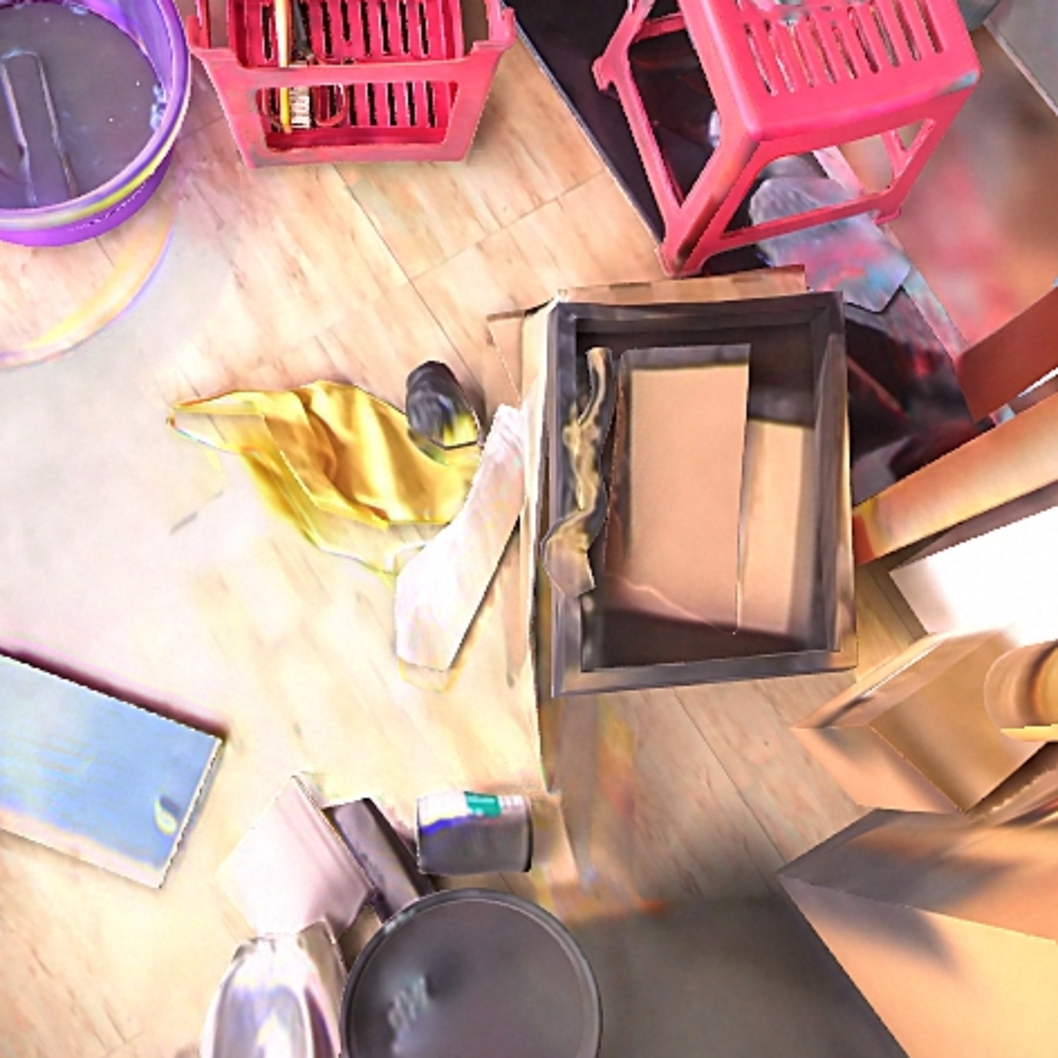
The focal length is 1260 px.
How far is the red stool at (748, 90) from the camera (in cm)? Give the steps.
Physical size: about 39.5 cm
Opposite edges: (632, 131), (961, 17)
Apparent size = sqrt((961 - 632)^2 + (131 - 17)^2) = 348 px
Distance from the camera = focal length * physical size / apparent size = 1260 * 39.5 / 348 = 143.0 cm
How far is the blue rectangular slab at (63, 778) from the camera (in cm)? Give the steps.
Physical size: about 18.1 cm
Opposite edges: (38, 842), (97, 692)
Apparent size = sqrt((97 - 38)^2 + (842 - 692)^2) = 161 px
Distance from the camera = focal length * physical size / apparent size = 1260 * 18.1 / 161 = 141.7 cm
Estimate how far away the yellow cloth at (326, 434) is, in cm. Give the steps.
Physical size: about 14.5 cm
Opposite edges: (302, 488), (350, 385)
Apparent size = sqrt((350 - 302)^2 + (488 - 385)^2) = 114 px
Distance from the camera = focal length * physical size / apparent size = 1260 * 14.5 / 114 = 160.3 cm
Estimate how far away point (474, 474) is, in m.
1.536
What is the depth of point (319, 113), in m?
1.557
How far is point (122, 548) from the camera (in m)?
1.495
